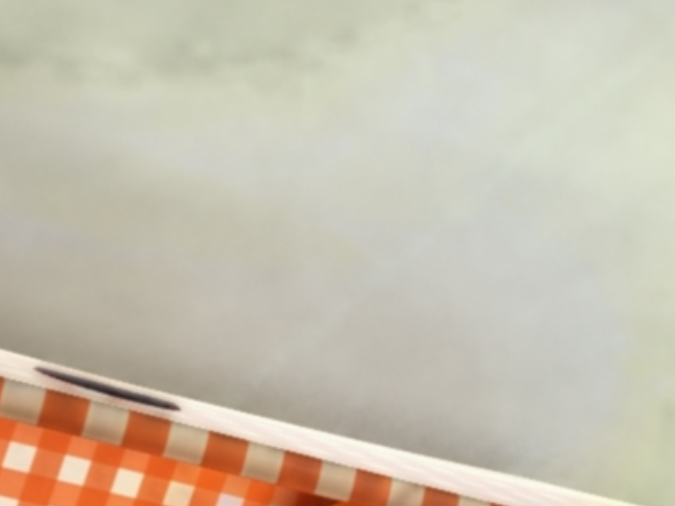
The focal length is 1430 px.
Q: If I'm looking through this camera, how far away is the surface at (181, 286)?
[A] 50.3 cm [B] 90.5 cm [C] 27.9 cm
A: C
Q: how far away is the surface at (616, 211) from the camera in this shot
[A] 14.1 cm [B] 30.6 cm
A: B
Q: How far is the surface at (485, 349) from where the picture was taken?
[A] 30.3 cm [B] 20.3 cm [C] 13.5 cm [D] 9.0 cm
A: A
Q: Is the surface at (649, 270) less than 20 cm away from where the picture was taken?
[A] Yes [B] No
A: B
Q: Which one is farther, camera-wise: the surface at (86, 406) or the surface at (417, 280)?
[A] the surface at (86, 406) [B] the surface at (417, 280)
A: B
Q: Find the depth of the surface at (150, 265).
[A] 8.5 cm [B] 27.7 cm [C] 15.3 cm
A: B
